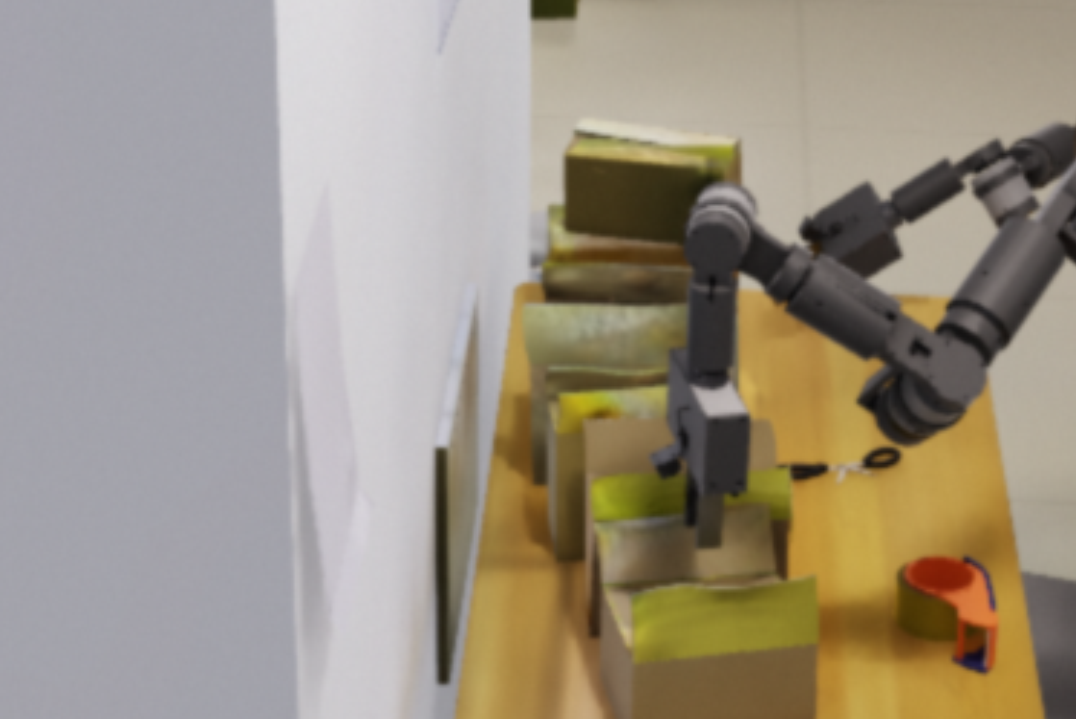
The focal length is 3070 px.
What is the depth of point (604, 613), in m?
3.104
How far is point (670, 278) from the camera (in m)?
3.495
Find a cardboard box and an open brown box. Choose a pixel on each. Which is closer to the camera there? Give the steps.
Cardboard box: pixel (613, 174), depth ≈ 369.6 cm
Open brown box: pixel (690, 625), depth ≈ 298.7 cm
Comparison: 298.7 < 369.6
Closer to the camera: open brown box
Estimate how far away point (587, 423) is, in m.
3.242
